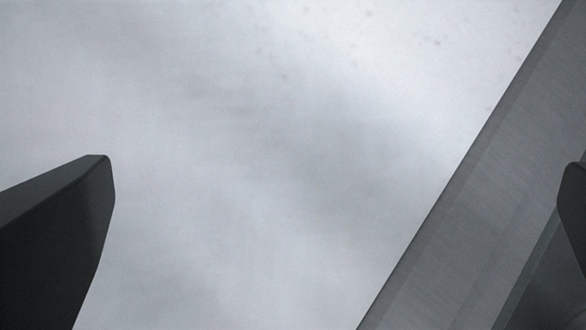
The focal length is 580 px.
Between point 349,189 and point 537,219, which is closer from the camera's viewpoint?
point 349,189

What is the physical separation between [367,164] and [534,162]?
8.0cm

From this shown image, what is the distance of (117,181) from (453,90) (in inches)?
5.92

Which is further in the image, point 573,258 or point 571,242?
point 573,258

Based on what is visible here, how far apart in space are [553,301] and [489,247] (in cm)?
19.5

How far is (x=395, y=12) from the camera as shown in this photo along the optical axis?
0.262 metres

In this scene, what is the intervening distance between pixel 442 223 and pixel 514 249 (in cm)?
4.1

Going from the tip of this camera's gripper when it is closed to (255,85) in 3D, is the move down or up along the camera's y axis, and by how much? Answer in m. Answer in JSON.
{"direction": "up", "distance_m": 0.036}

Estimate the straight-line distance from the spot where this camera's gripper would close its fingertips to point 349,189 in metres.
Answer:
0.123

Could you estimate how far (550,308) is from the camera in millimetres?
398

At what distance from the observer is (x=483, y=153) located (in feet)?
0.831

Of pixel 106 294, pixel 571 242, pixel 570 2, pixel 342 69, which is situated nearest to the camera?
pixel 571 242

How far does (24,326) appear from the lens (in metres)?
0.080

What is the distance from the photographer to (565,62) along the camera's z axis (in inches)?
10.97

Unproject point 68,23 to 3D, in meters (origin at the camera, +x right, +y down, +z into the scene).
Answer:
(-0.084, -0.053, 0.218)

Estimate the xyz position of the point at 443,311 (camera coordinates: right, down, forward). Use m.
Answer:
(0.059, 0.058, 0.229)

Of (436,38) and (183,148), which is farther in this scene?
(436,38)

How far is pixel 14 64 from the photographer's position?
0.208m

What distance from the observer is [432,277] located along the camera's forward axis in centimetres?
23.1

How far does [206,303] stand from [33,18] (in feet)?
0.401

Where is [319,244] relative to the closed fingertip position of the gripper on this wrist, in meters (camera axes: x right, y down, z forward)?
(0.001, 0.027, 0.112)

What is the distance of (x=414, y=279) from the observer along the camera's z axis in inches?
9.03

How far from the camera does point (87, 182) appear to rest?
0.097m

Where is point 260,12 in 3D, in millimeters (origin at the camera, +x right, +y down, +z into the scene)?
(-13, -64, 242)

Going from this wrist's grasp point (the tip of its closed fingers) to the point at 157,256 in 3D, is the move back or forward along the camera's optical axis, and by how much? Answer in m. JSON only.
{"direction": "forward", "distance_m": 0.094}

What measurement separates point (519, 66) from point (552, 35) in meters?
0.026

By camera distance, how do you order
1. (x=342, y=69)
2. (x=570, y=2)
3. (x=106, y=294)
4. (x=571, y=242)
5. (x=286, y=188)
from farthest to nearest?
(x=570, y=2) → (x=342, y=69) → (x=286, y=188) → (x=106, y=294) → (x=571, y=242)
